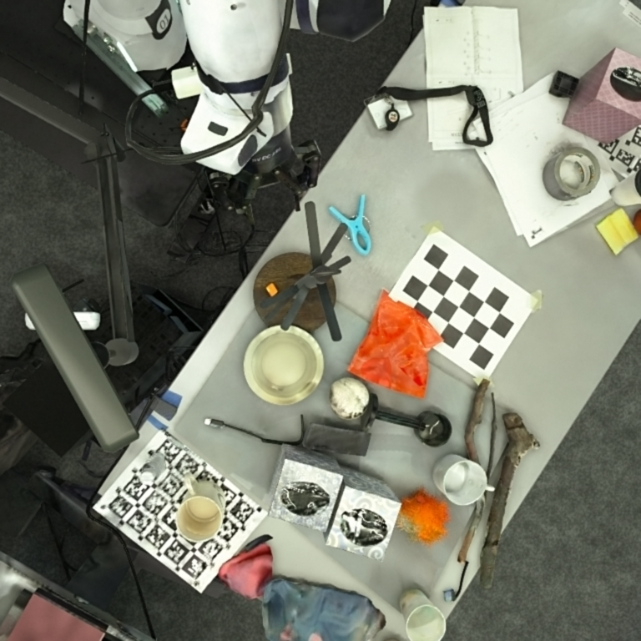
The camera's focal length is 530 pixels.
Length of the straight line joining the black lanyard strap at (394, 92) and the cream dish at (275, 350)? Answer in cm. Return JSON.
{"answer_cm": 59.0}
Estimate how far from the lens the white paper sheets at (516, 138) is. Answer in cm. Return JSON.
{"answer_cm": 114.4}
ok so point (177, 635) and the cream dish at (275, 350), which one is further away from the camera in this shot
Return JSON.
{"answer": "point (177, 635)"}
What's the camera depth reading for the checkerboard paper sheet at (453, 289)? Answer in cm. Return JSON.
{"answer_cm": 113.3}
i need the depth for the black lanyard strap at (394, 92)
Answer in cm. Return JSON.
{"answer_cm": 110.6}
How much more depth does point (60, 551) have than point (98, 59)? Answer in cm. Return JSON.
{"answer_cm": 75.5}
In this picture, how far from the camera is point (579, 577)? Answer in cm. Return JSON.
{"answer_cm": 193.2}
